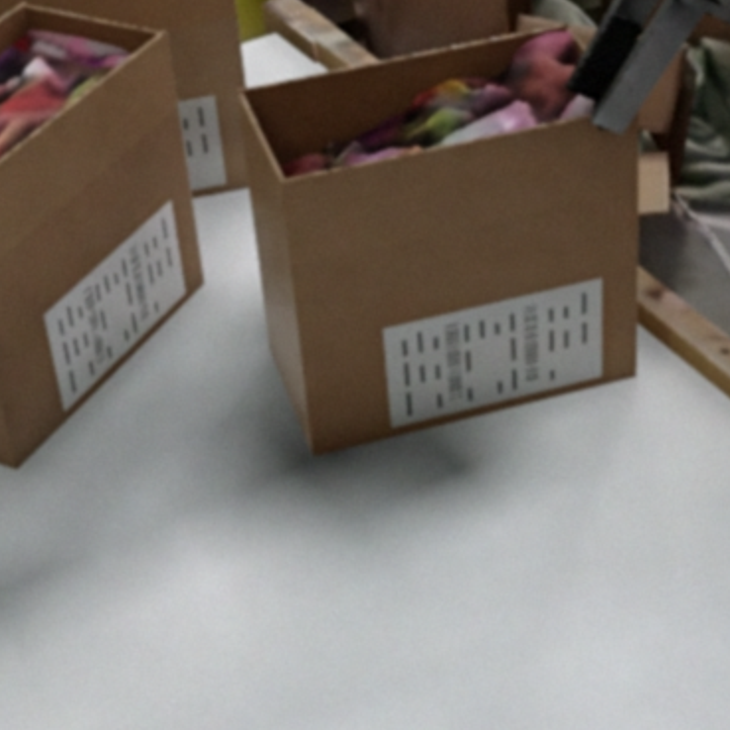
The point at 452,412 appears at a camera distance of 1050 millimetres.
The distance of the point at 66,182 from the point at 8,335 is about 90 millimetres.
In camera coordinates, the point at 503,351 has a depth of 1034 millimetres.
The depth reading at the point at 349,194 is 945 millimetres.
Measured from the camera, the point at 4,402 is 1023 millimetres away.
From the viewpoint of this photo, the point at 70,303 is 1054 millimetres away.
